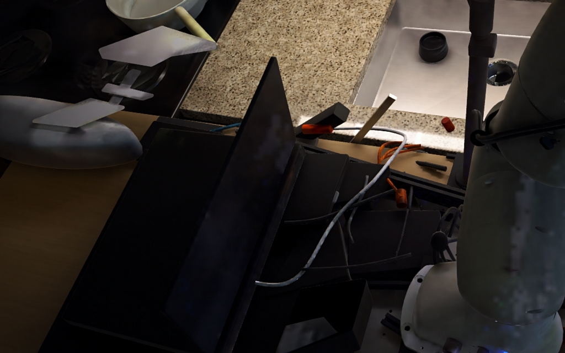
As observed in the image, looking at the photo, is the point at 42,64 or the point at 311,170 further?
the point at 42,64

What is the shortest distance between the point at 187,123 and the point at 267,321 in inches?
20.99

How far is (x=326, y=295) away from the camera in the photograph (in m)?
0.993

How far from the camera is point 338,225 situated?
1090 mm

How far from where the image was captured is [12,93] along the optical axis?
5.584 ft

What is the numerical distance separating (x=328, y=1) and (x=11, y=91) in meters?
0.852

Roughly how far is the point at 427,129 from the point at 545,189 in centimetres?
70.6

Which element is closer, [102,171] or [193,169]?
[193,169]

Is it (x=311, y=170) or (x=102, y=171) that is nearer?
(x=311, y=170)

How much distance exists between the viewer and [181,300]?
0.785 metres

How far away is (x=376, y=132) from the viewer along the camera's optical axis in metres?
1.345

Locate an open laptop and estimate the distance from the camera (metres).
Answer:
[198,226], 0.793 metres

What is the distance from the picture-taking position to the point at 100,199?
1.338 m

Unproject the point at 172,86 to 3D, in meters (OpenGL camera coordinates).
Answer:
(-0.264, 0.216, -1.568)

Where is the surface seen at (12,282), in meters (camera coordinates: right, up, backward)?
(-0.524, -0.205, -1.270)

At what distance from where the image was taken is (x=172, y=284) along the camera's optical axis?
75.6 centimetres

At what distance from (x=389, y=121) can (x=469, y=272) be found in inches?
30.27

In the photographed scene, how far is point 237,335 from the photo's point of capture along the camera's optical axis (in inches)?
38.77

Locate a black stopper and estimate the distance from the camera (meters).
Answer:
(437, 43), 1.591 meters
